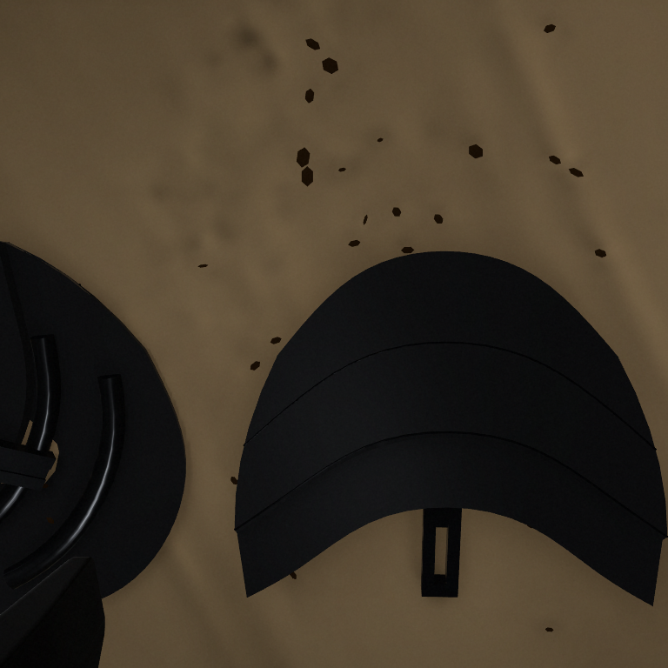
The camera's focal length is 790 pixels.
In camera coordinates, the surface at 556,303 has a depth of 0.14 meters.
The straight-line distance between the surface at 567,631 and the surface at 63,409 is 0.11 meters.
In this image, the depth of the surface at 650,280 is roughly 0.15 meters.
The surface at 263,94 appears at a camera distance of 0.15 meters.
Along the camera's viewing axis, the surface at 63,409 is 0.16 meters out.
